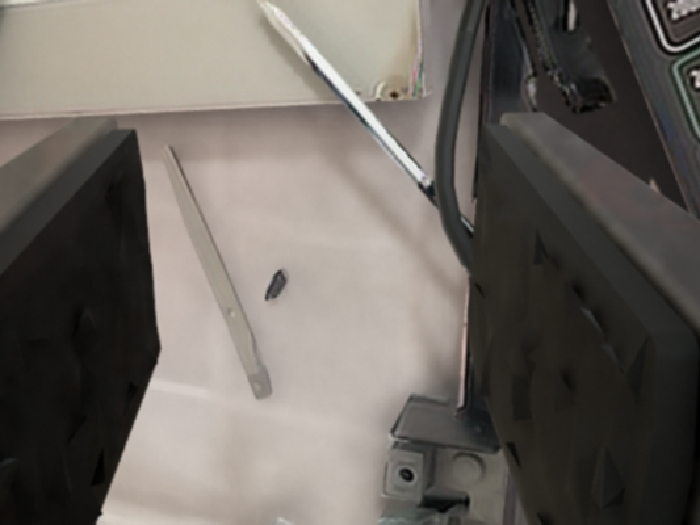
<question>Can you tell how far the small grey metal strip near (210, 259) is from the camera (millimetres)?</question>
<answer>176</answer>
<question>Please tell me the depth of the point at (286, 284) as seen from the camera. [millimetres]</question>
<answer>173</answer>
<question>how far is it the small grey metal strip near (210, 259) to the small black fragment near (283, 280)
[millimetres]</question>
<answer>17</answer>
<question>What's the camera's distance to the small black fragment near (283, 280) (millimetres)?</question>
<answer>171</answer>
